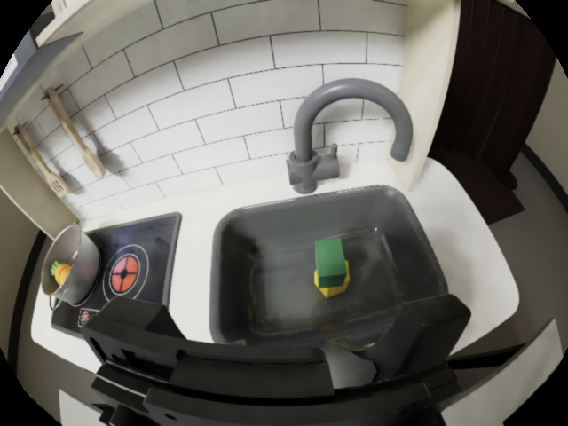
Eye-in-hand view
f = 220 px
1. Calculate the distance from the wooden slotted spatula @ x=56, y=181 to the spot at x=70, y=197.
It comes to 67 mm.
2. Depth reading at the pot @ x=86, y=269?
It's about 201 mm away.
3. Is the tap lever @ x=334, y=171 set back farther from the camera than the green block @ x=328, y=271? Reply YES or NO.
YES
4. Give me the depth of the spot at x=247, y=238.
Depth: 286 mm.
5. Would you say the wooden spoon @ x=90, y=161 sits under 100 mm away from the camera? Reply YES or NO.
NO
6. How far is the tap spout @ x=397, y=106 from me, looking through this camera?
Estimated at 160 mm.
